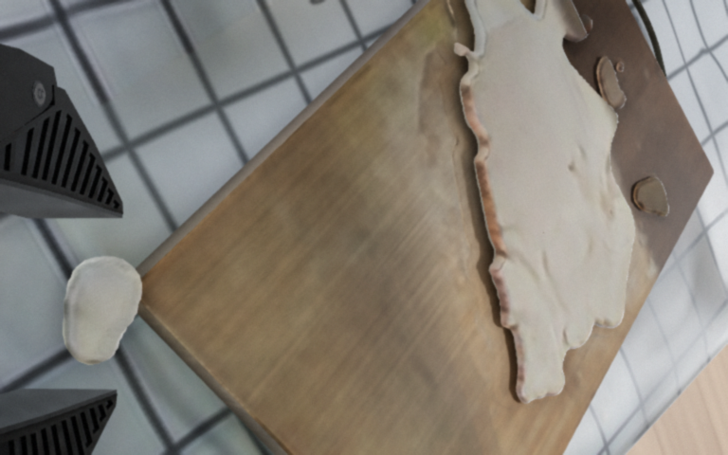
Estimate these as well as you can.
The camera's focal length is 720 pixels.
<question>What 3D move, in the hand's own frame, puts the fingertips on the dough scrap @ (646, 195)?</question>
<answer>right: 22.4 cm, then up: 5.5 cm, then forward: 19.0 cm</answer>
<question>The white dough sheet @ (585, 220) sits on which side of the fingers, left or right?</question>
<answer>right</answer>
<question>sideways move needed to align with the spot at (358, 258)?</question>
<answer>right: 7.5 cm</answer>
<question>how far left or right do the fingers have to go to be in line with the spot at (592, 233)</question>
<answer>right: 18.6 cm</answer>
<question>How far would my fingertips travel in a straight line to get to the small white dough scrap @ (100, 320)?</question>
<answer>about 2.1 cm</answer>
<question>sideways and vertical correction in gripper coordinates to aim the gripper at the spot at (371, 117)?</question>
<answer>right: 8.0 cm, then up: 7.3 cm</answer>
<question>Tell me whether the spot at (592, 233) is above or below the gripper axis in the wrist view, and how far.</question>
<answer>up: 3.2 cm</answer>
